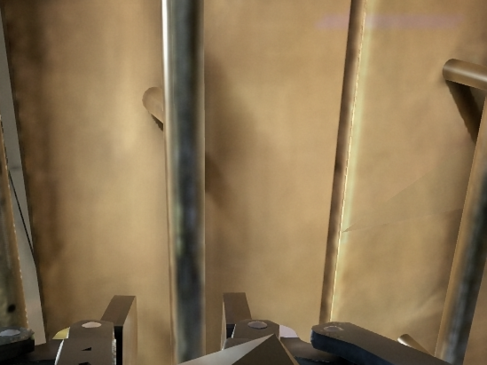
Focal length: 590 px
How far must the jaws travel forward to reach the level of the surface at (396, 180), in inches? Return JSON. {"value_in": 2.1}
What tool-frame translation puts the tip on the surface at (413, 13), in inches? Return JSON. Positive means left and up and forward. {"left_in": -3.3, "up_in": 4.2, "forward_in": 1.3}
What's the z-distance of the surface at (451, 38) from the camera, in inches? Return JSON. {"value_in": 8.9}
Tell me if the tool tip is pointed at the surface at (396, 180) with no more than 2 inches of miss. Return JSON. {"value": false}
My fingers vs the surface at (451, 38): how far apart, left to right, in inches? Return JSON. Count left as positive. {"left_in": -4.0}
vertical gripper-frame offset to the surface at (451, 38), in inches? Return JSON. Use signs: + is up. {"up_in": 3.9}
